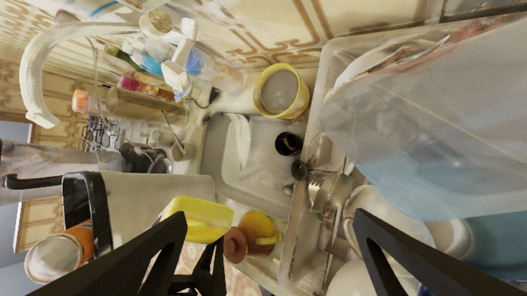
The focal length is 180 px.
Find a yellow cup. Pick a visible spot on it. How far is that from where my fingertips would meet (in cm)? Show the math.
Where the fingertips would meet: pixel (270, 219), depth ~ 10.4 cm
Yellow cup: pixel (273, 91), depth ~ 40.2 cm
Ahead = object depth - fingertip depth = 40.2 - 10.4 = 29.8 cm
Right of the fingertips ~ 0.8 cm
Down from the fingertips ~ -16.4 cm
Straight-line distance = sqrt(ahead**2 + right**2 + down**2) = sqrt(29.8**2 + 0.8**2 + (-16.4)**2) = 34.0 cm
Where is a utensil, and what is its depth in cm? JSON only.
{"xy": [338, 197], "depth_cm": 27.0}
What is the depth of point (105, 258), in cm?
6.1
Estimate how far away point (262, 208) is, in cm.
54.7
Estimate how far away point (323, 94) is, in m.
0.300
